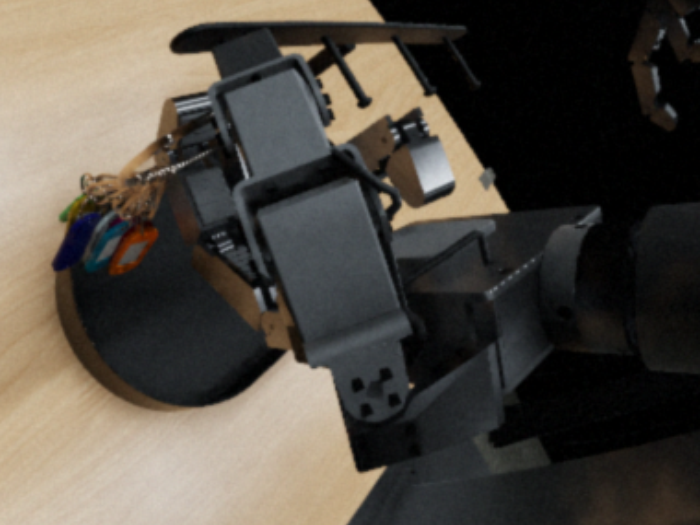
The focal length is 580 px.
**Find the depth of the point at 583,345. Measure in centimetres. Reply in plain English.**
Roughly 17.5 cm from the viewpoint.

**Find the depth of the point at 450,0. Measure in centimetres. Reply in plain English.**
Roughly 149.5 cm from the viewpoint.

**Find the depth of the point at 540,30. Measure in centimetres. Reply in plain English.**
Roughly 140.9 cm from the viewpoint.

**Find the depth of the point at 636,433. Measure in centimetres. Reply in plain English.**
Roughly 174.2 cm from the viewpoint.

